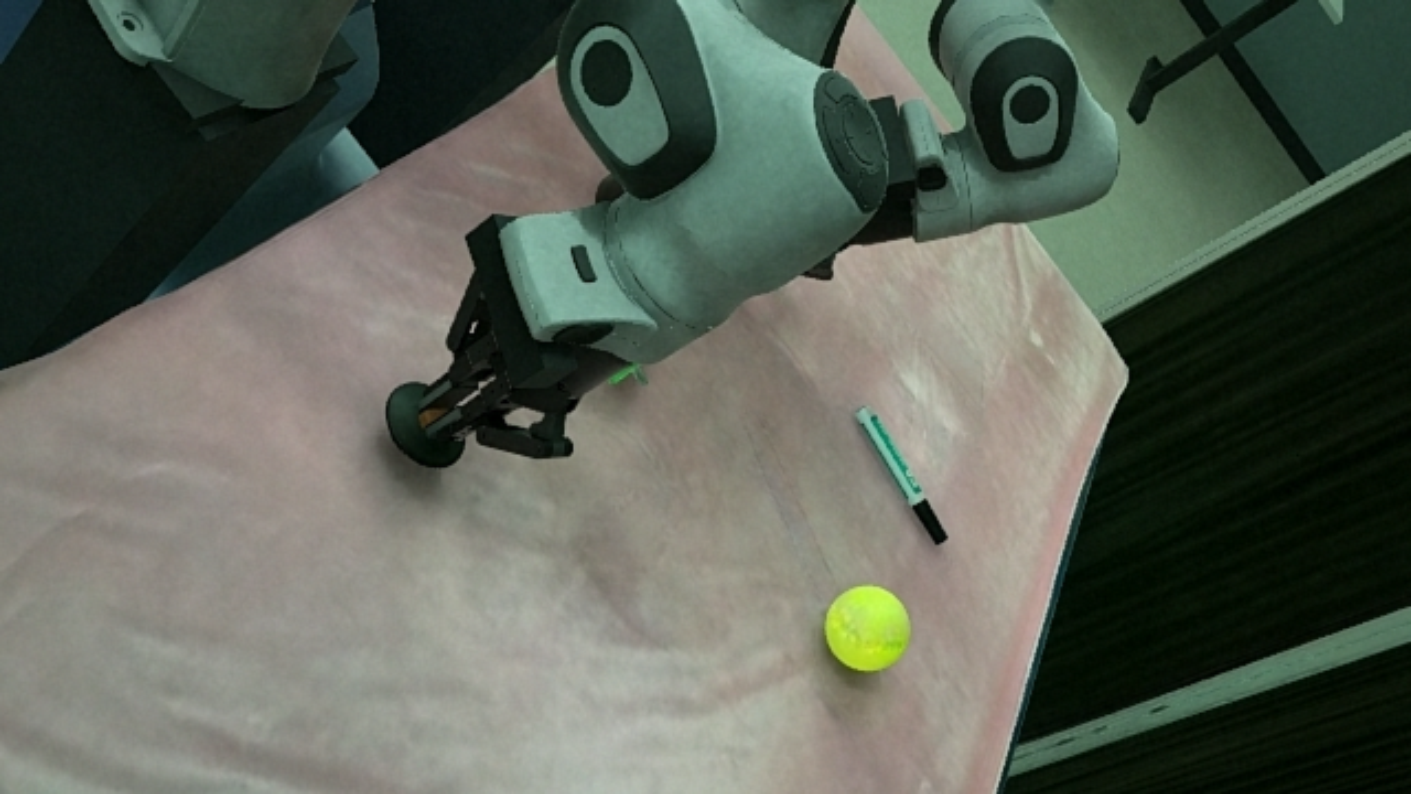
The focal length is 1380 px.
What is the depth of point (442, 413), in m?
0.87
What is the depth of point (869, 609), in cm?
107.7
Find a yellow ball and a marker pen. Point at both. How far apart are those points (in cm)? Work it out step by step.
Yellow ball: at (867, 642), depth ~ 107.2 cm
Marker pen: at (911, 492), depth ~ 129.0 cm
Gap across the image ~ 12.2 cm
Depth gap = 129.0 - 107.2 = 21.8 cm
Total distance = sqrt(gap across the image**2 + depth gap**2) = sqrt(12.2**2 + 21.8**2) = 25.0 cm
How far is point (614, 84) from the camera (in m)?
0.68
